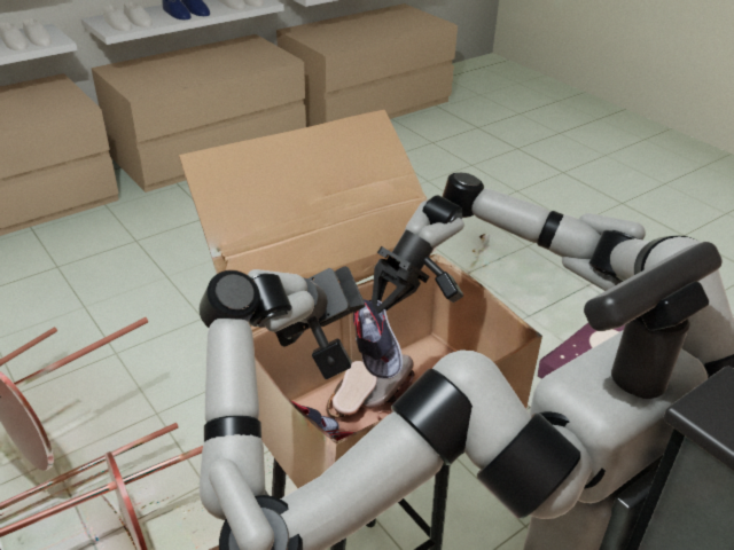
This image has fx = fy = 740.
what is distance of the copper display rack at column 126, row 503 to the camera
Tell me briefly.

Estimated at 1679 mm.

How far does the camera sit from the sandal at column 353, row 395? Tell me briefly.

Estimated at 1422 mm.

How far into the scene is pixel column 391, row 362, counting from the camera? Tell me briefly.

Roughly 1186 mm.

